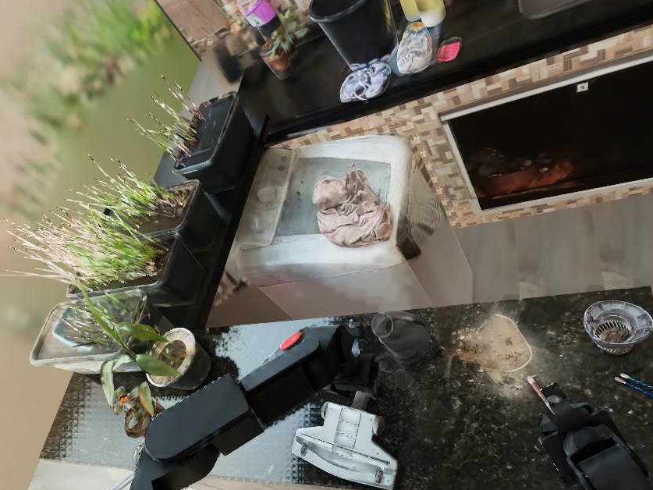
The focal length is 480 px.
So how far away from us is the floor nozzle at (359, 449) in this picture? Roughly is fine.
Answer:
89 cm
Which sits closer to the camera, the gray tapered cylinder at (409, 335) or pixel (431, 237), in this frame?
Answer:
the gray tapered cylinder at (409, 335)
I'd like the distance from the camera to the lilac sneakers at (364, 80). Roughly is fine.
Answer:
175 cm
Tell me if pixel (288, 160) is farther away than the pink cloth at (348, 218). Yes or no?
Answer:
yes
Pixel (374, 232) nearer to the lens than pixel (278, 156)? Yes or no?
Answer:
yes
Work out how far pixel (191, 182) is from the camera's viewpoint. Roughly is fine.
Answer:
147 cm
